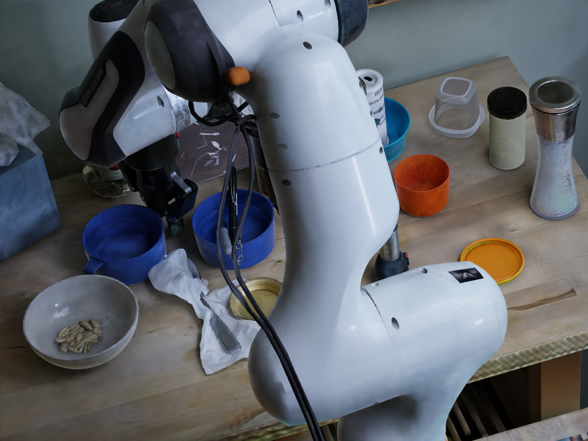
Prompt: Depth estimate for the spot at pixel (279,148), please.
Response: 1.53 m.

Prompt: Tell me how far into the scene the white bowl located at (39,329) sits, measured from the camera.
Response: 2.10 m.

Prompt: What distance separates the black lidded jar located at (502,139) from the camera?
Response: 2.22 m.

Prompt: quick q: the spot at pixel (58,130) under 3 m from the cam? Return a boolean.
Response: True

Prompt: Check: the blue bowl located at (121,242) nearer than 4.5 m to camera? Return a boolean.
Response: True

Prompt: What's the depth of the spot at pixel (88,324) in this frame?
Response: 2.11 m.

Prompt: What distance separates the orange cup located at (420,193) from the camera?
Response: 2.17 m.

